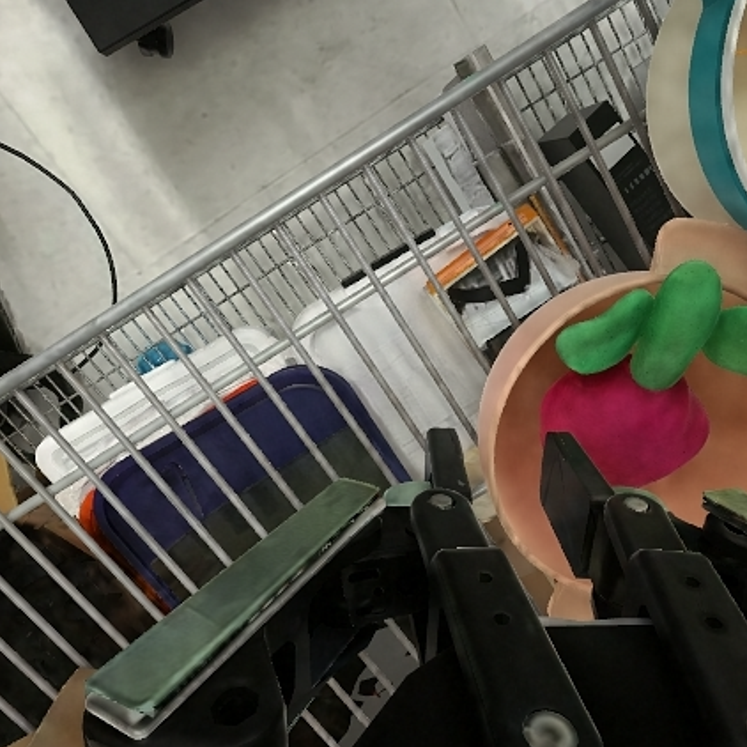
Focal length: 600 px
the magenta plush vegetable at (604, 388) alignment move from the gripper axis - 1.7 inches right, 0.3 inches up
gripper translation to pixel (726, 296) - 3.4 inches right, 1.5 inches up, 1.9 inches forward
forward reach from fingertips to the magenta plush vegetable - 1.6 inches
forward reach from fingertips to pixel (377, 376) - 3.2 inches
finger-to-pixel (489, 69) gap - 5.6 inches
sideways alignment to pixel (377, 376) - 1.4 inches left
